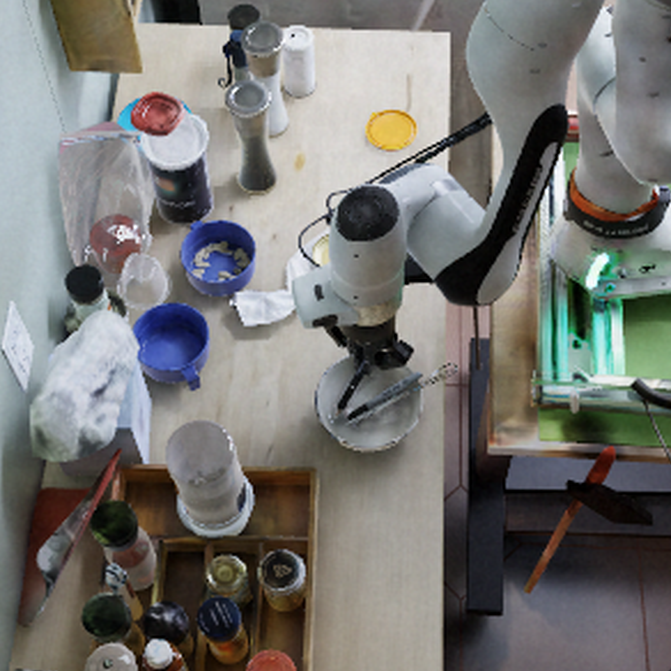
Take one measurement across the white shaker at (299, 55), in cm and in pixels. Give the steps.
Actual span ≈ 11.8 cm
Opposite edges: (299, 25), (299, 98)
Span in the image = 98 − 25 = 73 px
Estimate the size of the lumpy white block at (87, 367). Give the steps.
Actual span ≈ 18.9 cm
Opposite edges: (60, 461), (104, 310)
Span in the image = √((104 − 60)² + (461 − 310)²) = 157 px
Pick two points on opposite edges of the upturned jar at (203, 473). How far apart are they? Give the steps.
Actual span ≈ 7.7 cm
Opposite edges: (175, 483), (238, 461)
Span in the image = √((238 − 175)² + (483 − 461)²) = 67 px
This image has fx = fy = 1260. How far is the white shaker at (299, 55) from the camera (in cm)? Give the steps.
Depth = focal length × actual span ÷ span in the image = 1260 × 11.8 ÷ 73 = 203.7 cm
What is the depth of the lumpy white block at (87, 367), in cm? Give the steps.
Depth = focal length × actual span ÷ span in the image = 1260 × 18.9 ÷ 157 = 151.7 cm
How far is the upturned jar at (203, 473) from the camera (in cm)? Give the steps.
Depth = focal length × actual span ÷ span in the image = 1260 × 7.7 ÷ 67 = 144.8 cm
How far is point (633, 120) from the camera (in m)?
1.469
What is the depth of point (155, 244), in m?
1.851
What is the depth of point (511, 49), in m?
1.246
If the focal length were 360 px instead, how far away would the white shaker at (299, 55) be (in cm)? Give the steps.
Depth = focal length × actual span ÷ span in the image = 360 × 11.8 ÷ 73 = 58.2 cm
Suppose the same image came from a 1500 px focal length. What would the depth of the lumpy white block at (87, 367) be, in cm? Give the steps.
Depth = focal length × actual span ÷ span in the image = 1500 × 18.9 ÷ 157 = 180.6 cm
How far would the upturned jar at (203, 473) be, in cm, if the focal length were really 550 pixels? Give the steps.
Depth = focal length × actual span ÷ span in the image = 550 × 7.7 ÷ 67 = 63.2 cm
